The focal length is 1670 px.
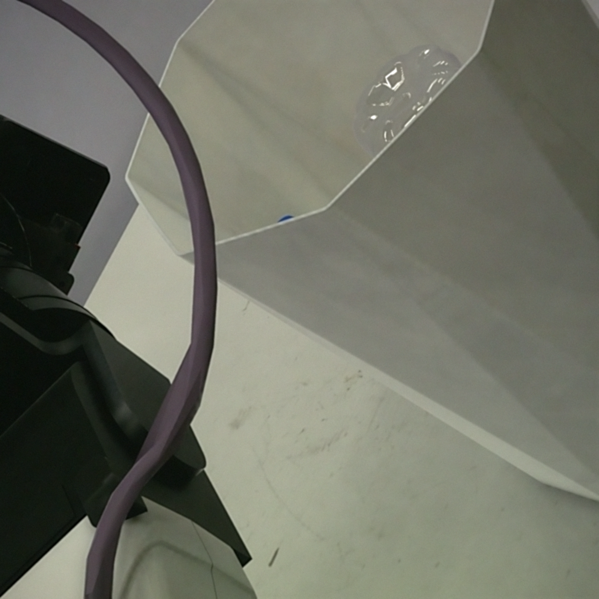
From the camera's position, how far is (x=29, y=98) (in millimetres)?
1342

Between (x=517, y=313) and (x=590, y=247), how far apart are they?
4.2 cm

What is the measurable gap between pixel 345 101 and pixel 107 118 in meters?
0.551

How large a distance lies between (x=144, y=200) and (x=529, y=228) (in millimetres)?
181

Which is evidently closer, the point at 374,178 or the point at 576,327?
the point at 374,178

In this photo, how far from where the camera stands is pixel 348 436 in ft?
3.419

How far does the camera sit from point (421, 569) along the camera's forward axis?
3.070ft

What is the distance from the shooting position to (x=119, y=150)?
1.399m

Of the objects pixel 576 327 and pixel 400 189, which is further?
pixel 576 327

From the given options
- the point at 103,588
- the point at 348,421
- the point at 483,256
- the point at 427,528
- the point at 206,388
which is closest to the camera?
the point at 103,588

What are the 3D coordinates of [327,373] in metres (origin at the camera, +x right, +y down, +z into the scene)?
(0.018, 0.048, 1.092)

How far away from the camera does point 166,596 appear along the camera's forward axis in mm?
408

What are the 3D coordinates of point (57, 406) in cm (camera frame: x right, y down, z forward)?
(-6.6, 2.9, 45.4)

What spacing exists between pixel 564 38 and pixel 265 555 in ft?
1.451

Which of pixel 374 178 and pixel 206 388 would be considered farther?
pixel 206 388

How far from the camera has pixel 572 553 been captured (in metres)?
0.870

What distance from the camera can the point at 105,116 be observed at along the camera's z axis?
54.71 inches

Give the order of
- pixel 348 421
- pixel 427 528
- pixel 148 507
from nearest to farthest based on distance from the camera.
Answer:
pixel 148 507 < pixel 427 528 < pixel 348 421

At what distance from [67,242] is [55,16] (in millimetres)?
137

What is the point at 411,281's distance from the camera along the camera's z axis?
702mm

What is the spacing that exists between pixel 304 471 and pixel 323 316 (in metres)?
0.328

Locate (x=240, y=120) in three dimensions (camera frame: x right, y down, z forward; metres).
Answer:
(-0.030, -0.091, 0.850)

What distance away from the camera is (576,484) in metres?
0.851
